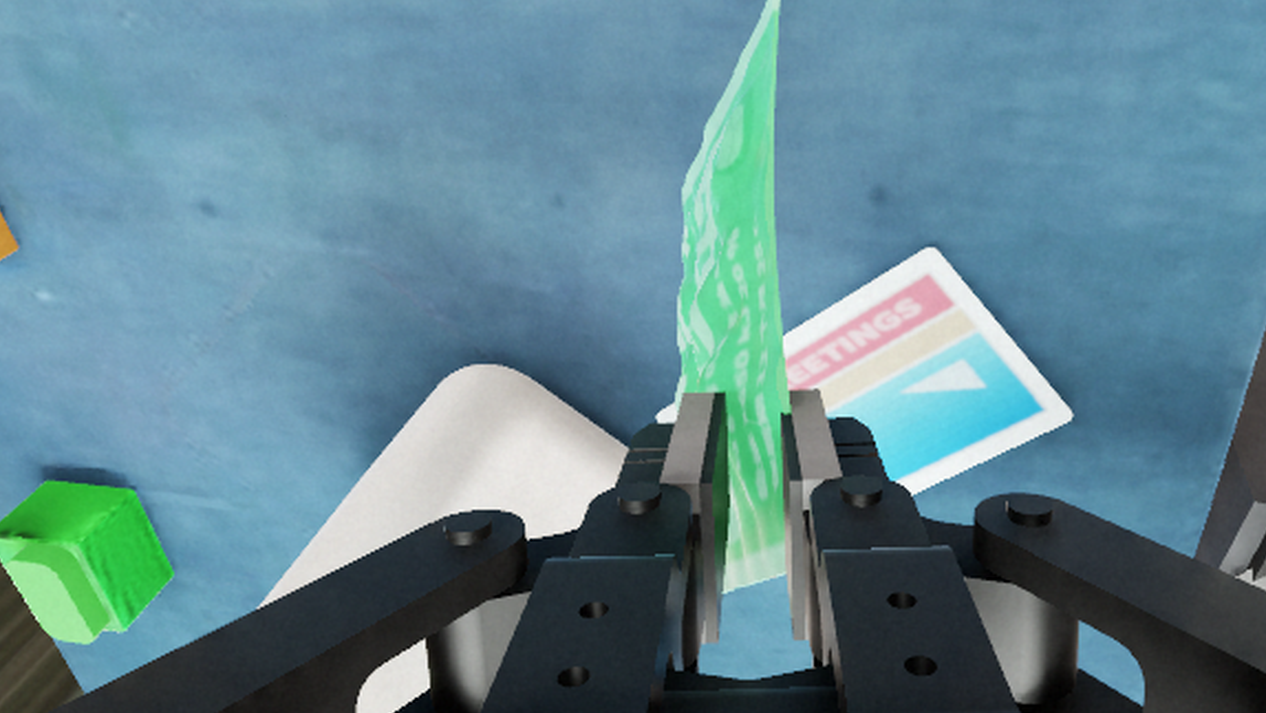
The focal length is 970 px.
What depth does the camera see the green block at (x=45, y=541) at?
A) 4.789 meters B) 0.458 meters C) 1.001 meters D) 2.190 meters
B

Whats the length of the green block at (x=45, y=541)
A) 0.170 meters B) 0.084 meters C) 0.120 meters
B

